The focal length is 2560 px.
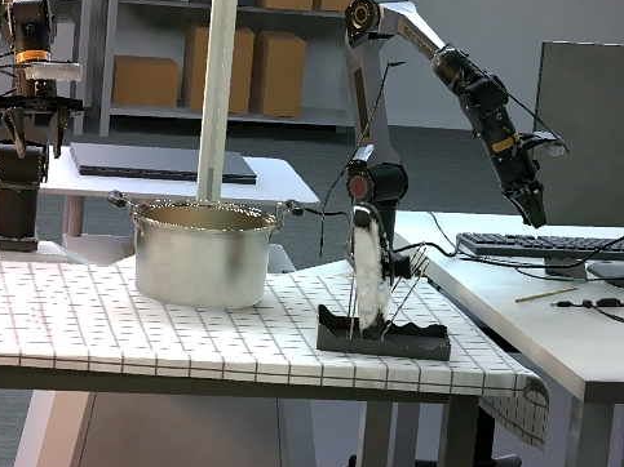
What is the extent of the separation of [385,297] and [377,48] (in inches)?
26.15

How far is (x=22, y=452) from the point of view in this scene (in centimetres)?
466.2

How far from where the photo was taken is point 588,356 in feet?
12.584

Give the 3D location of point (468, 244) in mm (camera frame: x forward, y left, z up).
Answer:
(4534, -277, -19)

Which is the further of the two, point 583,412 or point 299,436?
point 299,436

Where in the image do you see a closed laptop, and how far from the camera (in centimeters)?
(167, 164), 463.8 centimeters

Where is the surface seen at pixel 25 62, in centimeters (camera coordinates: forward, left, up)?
(389.0, 43.6, 26.0)

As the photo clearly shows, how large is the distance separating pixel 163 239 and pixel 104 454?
25.31 inches

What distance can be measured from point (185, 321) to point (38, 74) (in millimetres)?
440

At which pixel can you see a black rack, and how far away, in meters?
[346, 336], 3.807 meters

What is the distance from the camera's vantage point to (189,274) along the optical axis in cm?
389.1

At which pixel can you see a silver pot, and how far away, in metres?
(220, 254), 3.889 metres

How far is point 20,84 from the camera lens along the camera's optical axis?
12.894 feet

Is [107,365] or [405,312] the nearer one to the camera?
[107,365]

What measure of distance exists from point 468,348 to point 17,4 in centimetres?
88.4

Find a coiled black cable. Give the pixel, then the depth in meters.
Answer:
[602, 302], 4.171 meters

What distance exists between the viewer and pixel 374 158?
13.858 feet

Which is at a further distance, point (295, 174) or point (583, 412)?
point (295, 174)

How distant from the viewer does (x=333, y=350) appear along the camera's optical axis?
12.184 ft

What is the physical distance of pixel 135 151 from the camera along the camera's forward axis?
186.57 inches

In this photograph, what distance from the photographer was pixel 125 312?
3.841 metres
